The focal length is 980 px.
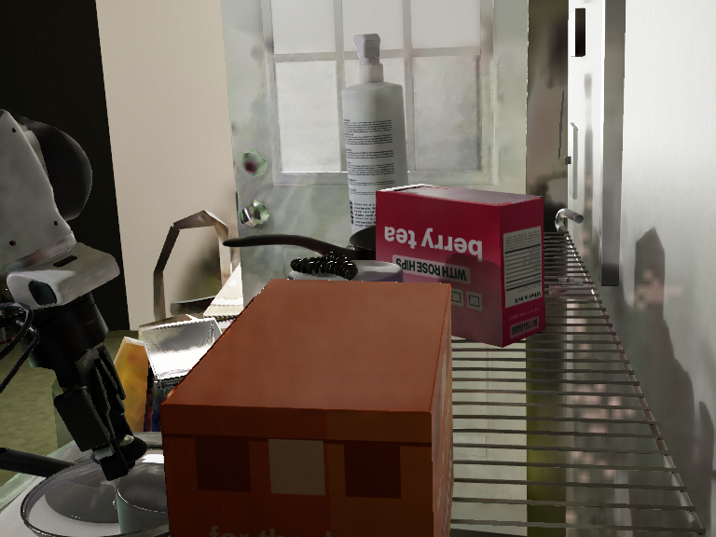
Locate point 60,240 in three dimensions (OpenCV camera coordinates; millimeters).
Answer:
(-266, -25, 870)

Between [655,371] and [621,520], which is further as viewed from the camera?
[621,520]

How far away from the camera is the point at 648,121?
0.875 meters

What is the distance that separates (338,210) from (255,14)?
1.780ft

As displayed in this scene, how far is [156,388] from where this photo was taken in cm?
252.7

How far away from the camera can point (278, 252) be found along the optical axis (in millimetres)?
2634

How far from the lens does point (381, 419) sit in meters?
0.375

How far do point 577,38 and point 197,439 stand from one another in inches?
42.23

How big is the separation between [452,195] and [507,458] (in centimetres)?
182.2

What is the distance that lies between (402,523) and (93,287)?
20.72 inches

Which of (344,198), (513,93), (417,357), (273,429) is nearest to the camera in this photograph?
(273,429)

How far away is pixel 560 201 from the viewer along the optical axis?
1.647 m

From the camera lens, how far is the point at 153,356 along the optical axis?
2.714m

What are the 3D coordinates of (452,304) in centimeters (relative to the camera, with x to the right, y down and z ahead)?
(8.5, 3.2, 87.2)

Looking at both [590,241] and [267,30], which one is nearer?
[590,241]

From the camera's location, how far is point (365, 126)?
1.233 meters

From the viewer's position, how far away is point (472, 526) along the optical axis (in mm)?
2664
